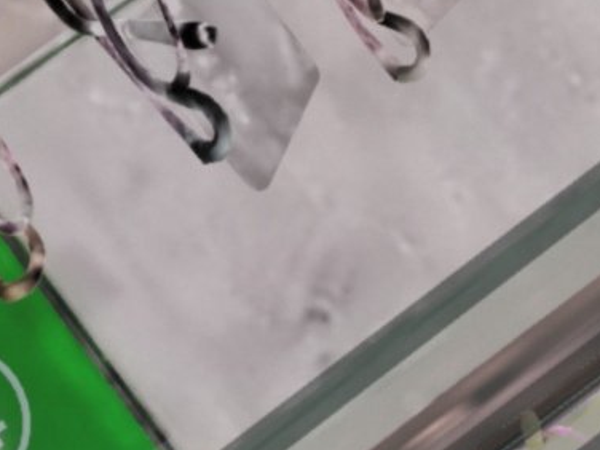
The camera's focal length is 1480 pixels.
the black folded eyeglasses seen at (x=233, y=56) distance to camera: 255 millimeters
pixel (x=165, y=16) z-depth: 228 millimeters
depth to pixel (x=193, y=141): 241 millimeters
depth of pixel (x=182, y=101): 234 millimeters
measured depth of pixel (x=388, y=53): 249 millimeters
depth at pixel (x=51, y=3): 256 millimeters
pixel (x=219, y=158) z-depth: 238 millimeters
